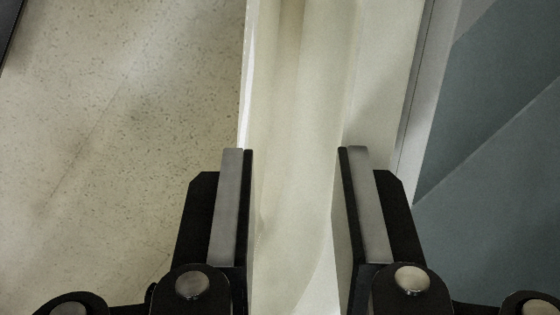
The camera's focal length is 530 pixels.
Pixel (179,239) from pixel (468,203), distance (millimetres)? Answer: 578 millimeters
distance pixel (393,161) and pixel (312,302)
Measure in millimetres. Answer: 47 millimeters
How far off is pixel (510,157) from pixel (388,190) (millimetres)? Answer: 529 millimeters
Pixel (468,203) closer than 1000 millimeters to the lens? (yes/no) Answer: Yes
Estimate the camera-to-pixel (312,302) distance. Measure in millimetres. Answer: 152 millimeters
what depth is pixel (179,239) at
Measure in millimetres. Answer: 100 millimeters
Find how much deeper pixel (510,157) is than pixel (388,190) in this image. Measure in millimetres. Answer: 476 millimeters
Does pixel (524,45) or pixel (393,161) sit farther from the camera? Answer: Pixel (524,45)
